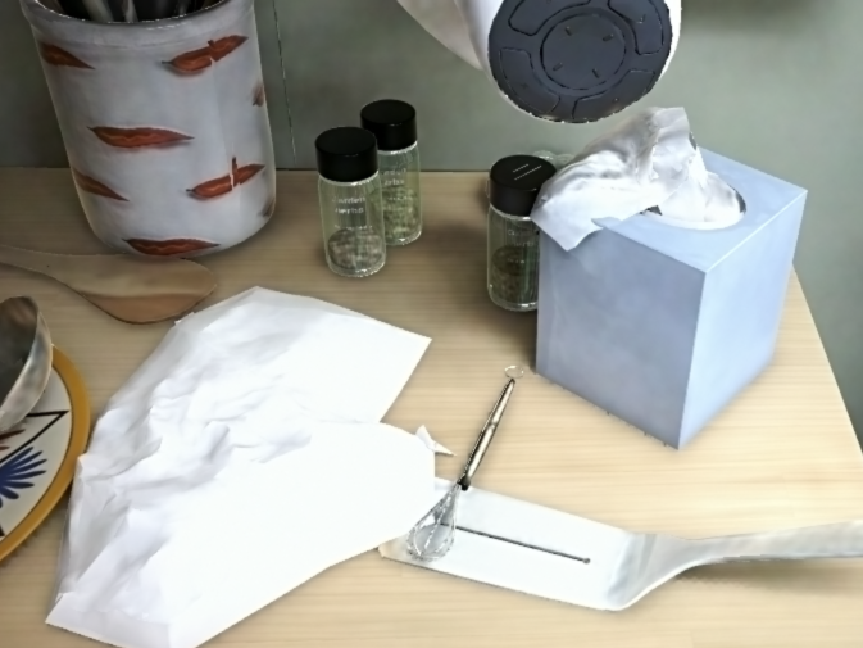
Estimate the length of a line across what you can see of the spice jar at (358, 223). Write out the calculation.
Physical size ≈ 4.0 cm
Opposite edges: (323, 226), (383, 221)
Apparent size = √((383 − 323)² + (226 − 221)²) = 60 px
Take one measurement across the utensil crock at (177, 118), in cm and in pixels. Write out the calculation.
Physical size ≈ 13.4 cm
Opposite edges: (61, 134), (266, 107)
Apparent size = √((266 − 61)² + (134 − 107)²) = 207 px
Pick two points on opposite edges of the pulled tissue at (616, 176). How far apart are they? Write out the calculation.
Physical size ≈ 9.6 cm
Opposite edges: (538, 193), (701, 159)
Apparent size = √((701 − 538)² + (193 − 159)²) = 167 px
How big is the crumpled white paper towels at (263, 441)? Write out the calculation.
Physical size ≈ 24.0 cm
Opposite edges: (59, 553), (421, 356)
Apparent size = √((421 − 59)² + (553 − 356)²) = 412 px
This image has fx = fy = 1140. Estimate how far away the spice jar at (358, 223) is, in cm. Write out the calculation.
Distance = focal length × physical size ÷ apparent size = 1140 × 4.0 ÷ 60 = 76.0 cm
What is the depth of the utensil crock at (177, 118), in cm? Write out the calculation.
Distance = focal length × physical size ÷ apparent size = 1140 × 13.4 ÷ 207 = 73.8 cm
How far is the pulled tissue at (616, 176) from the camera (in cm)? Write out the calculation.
Distance = focal length × physical size ÷ apparent size = 1140 × 9.6 ÷ 167 = 65.5 cm
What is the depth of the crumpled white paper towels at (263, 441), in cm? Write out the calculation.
Distance = focal length × physical size ÷ apparent size = 1140 × 24.0 ÷ 412 = 66.4 cm
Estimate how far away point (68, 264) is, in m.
0.783
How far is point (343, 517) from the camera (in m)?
0.597
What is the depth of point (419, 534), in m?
0.618
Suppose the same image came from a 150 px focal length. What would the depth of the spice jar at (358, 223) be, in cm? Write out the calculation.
Distance = focal length × physical size ÷ apparent size = 150 × 4.0 ÷ 60 = 10.0 cm
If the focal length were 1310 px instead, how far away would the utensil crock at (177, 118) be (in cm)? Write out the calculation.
Distance = focal length × physical size ÷ apparent size = 1310 × 13.4 ÷ 207 = 84.8 cm
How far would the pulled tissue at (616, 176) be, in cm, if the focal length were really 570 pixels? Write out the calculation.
Distance = focal length × physical size ÷ apparent size = 570 × 9.6 ÷ 167 = 32.8 cm
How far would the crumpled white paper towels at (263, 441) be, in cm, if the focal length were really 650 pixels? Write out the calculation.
Distance = focal length × physical size ÷ apparent size = 650 × 24.0 ÷ 412 = 37.9 cm
